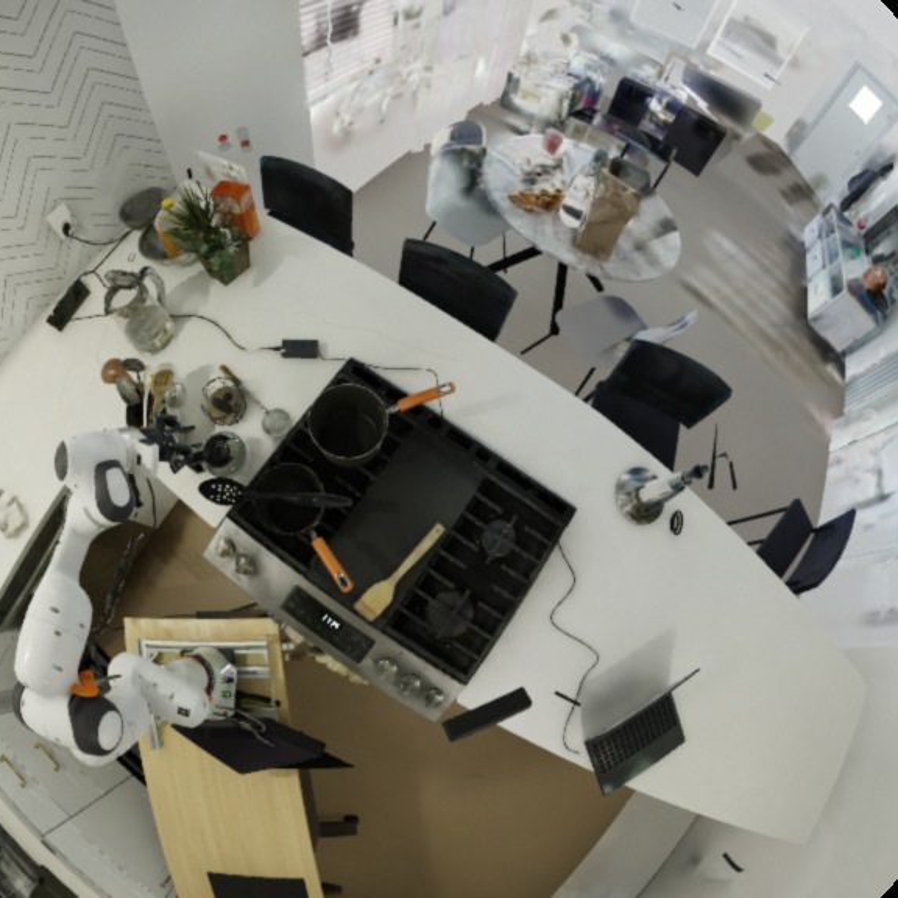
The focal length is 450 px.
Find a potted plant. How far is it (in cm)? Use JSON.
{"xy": [212, 251], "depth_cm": 117.4}
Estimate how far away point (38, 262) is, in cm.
114.5
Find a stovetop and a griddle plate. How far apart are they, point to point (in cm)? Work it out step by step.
Stovetop: at (429, 655), depth ≈ 103.8 cm
Griddle plate: at (370, 554), depth ≈ 111.1 cm
Difference in the image plane ≈ 28.7 cm
Depth difference = 111.1 - 103.8 = 7.3 cm
Distance = sqrt(difference in the image plane^2 + depth difference^2) = sqrt(28.7^2 + 7.3^2) = 29.6 cm
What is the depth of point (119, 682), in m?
0.72
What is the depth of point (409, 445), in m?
1.20
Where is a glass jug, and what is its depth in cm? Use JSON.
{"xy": [134, 311], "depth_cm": 107.4}
